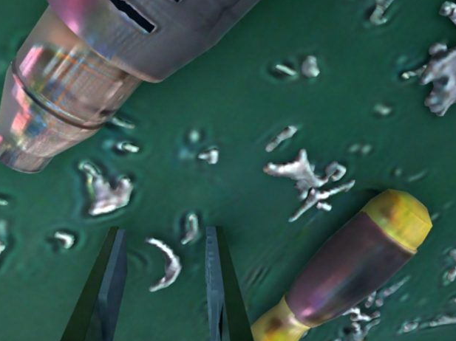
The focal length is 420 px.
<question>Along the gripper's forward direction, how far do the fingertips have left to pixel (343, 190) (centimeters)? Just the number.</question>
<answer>0.5</answer>
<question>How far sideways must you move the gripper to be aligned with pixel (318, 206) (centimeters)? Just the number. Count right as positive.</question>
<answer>+6.7</answer>
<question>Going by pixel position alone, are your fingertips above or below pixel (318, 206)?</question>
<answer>Below</answer>
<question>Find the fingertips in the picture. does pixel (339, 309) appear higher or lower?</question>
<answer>Lower</answer>
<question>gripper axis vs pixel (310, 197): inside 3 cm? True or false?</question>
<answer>False</answer>
